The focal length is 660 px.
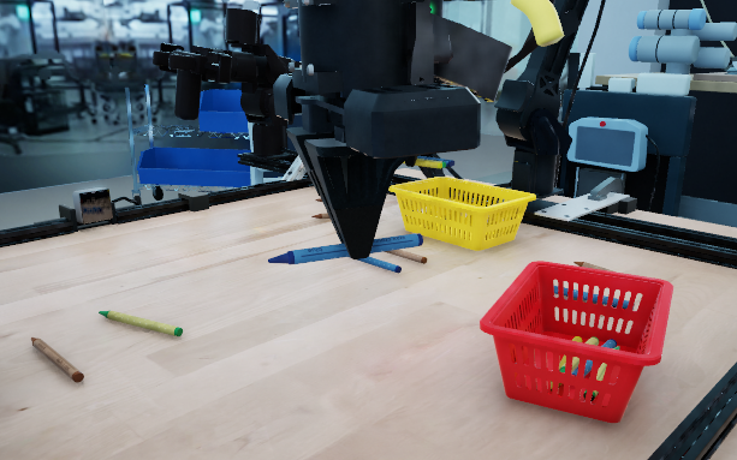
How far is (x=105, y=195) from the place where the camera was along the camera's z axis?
866mm

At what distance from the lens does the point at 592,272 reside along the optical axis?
21.68 inches

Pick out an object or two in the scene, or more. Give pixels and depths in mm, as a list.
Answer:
- red basket [522,342]: 438 mm
- blue crayon [303,256]: 364 mm
- yellow basket [474,226]: 775 mm
- brown crayon [72,372]: 478 mm
- yellow-green crayon [113,315]: 579 mm

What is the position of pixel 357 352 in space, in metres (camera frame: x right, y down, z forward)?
(-0.009, 0.098, 0.530)

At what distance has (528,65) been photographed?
2.953 feet

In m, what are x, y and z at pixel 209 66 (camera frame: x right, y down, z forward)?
(-0.268, -0.276, 1.124)

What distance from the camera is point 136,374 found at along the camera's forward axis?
0.49m

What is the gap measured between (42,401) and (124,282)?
232 millimetres

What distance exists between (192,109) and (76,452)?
850mm

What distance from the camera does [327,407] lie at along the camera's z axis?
0.45 meters

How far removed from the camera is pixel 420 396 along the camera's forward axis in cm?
46.5

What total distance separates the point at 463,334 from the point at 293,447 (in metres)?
0.21

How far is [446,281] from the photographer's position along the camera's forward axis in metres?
0.69

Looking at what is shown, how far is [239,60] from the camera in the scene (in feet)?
3.94

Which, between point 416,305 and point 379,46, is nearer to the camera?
point 379,46

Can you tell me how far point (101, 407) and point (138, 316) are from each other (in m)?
0.15

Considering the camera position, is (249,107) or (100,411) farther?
(249,107)

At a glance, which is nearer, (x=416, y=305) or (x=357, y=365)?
(x=357, y=365)
